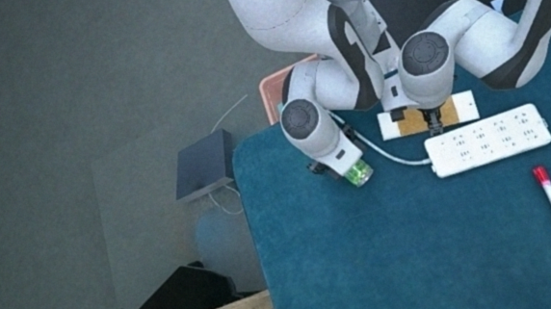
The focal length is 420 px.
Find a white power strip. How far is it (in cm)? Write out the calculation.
Location: (461, 148)
Opposite edges: (477, 121), (491, 161)
Apparent size = sqrt((491 - 477)^2 + (161 - 121)^2) = 42 px
Actual size: about 9.2 cm
Depth = focal length * actual size / apparent size = 420 * 9.2 / 42 = 92.0 cm
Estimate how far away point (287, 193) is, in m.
1.098
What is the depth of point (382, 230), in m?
0.977
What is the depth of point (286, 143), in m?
1.127
